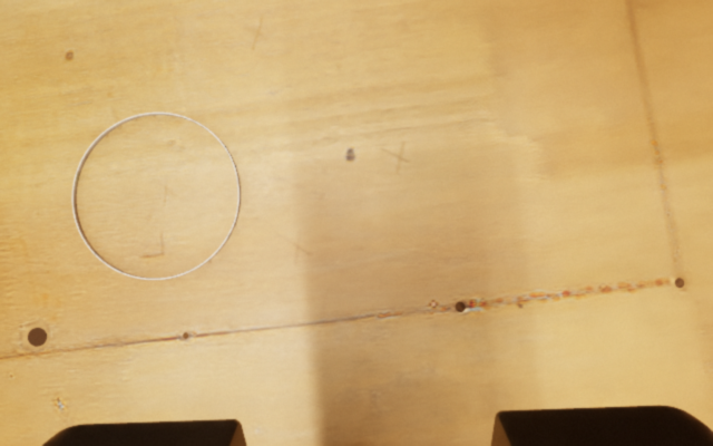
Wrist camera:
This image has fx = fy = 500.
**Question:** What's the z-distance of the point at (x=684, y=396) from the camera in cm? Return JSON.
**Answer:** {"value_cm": 22.6}

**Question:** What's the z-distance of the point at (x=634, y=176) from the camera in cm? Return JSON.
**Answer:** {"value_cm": 23.3}

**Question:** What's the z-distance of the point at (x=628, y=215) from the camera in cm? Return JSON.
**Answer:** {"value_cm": 23.2}

